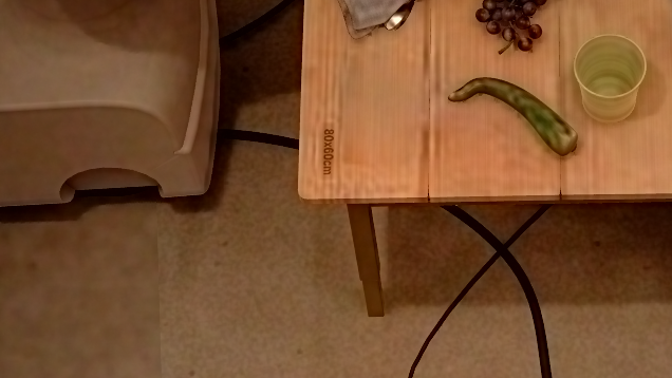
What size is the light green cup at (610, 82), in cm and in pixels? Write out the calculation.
True span ≈ 10.4 cm
Opposite edges: (610, 33), (610, 123)
Span in pixels = 123 − 33 = 90 px
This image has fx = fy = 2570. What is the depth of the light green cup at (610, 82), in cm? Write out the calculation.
Depth = focal length × true span ÷ span in pixels = 2570 × 10.4 ÷ 90 = 297.0 cm
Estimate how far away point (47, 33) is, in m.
3.102
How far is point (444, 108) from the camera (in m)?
2.902
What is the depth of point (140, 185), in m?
3.311
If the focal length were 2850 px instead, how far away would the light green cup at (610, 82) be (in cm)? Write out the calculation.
Depth = focal length × true span ÷ span in pixels = 2850 × 10.4 ÷ 90 = 329.3 cm
